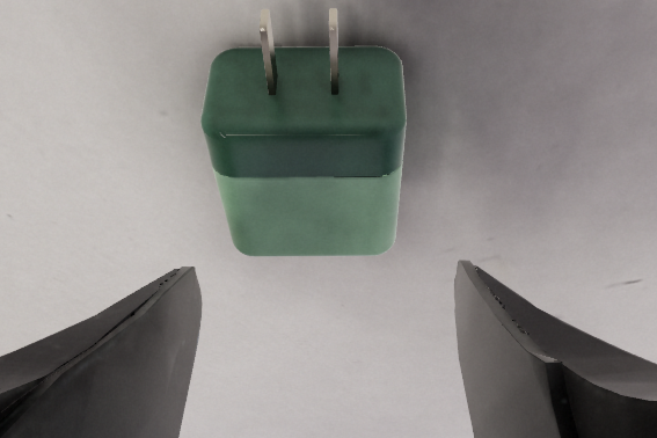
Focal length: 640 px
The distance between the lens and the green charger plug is 137 millimetres.
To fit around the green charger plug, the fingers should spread 40 millimetres.
